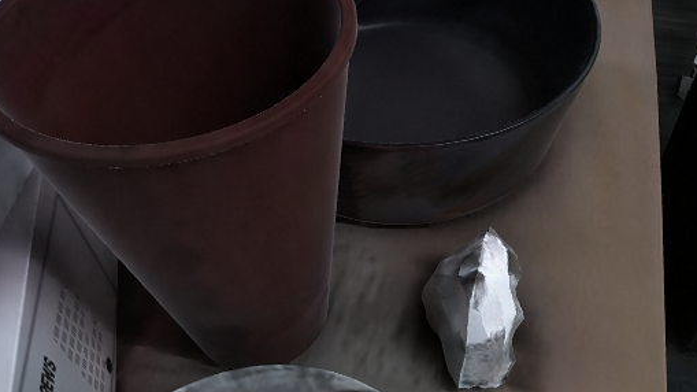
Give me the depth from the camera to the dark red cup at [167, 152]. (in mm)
132
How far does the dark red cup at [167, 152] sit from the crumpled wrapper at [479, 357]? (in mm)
134
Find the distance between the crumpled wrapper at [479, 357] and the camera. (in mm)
220
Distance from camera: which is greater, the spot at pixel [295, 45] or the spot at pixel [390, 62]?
spot at pixel [390, 62]
